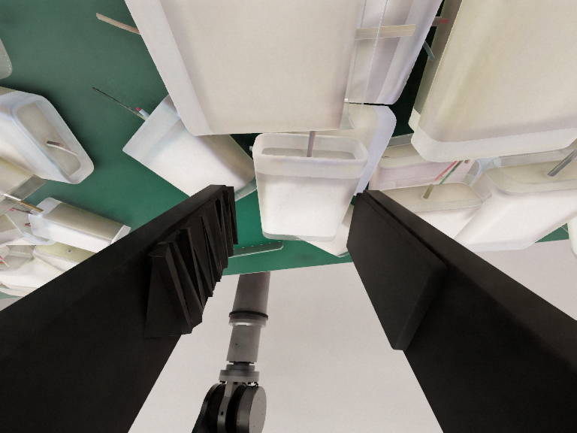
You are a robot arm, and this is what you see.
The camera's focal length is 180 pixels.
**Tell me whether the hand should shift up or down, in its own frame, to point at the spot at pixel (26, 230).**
Down.

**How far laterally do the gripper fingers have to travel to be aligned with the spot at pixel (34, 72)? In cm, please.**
Left 10.8 centimeters.

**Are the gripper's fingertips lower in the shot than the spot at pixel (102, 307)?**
No.

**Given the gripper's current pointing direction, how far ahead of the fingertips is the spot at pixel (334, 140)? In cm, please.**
0.6 centimeters.

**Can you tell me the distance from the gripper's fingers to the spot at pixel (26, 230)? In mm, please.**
221 millimeters.

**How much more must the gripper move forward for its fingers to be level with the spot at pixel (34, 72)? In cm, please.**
1.8 centimeters.

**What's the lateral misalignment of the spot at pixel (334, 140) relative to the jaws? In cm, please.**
Right 1.6 centimeters.

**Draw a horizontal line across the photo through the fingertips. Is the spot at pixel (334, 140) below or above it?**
Above.

